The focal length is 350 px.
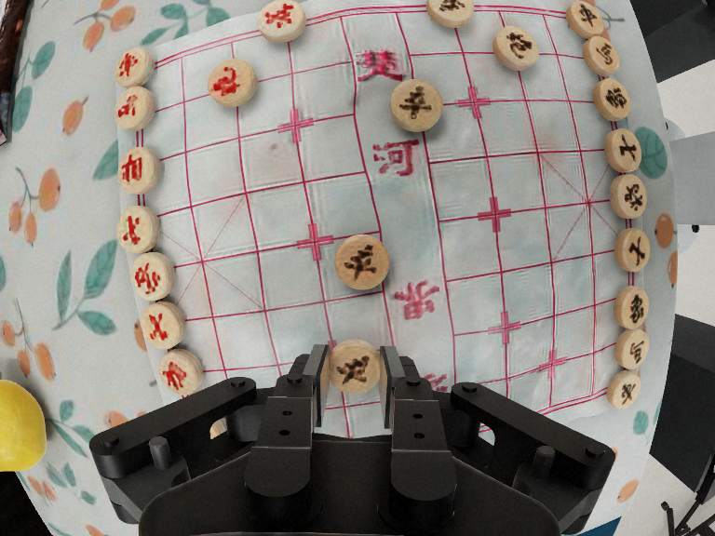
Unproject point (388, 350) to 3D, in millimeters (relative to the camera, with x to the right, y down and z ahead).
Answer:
(13, 35, 146)

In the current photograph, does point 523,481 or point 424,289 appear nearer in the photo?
point 523,481

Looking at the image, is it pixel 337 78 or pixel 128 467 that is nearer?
pixel 128 467

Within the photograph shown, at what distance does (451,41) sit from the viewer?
15.1cm

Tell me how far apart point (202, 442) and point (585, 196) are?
204 mm

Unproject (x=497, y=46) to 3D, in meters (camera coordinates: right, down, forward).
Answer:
(0.071, -0.113, 0.143)

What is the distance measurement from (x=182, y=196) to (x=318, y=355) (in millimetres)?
105

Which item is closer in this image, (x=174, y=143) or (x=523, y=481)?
(x=523, y=481)

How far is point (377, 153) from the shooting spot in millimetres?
159

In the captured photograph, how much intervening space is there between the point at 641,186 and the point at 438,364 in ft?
0.504

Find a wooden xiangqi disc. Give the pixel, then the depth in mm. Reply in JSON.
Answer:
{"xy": [125, 73], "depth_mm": 143}

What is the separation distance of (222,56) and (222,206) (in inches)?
3.25

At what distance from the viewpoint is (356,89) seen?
0.153 metres

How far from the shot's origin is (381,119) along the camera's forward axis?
0.516 feet

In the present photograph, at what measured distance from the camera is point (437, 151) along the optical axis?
158mm

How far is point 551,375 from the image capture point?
17.1 cm

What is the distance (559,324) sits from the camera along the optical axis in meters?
0.167

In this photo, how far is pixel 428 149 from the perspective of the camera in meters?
0.158
